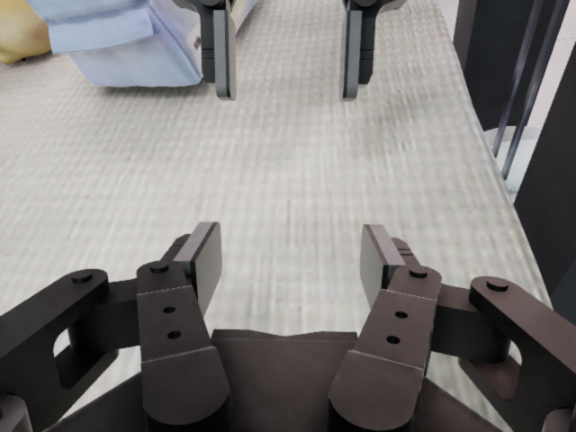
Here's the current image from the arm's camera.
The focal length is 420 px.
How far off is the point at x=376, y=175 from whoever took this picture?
23.8 cm

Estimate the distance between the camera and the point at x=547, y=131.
41.3 cm

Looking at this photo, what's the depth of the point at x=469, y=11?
72.6 cm

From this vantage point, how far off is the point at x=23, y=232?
25.3 cm

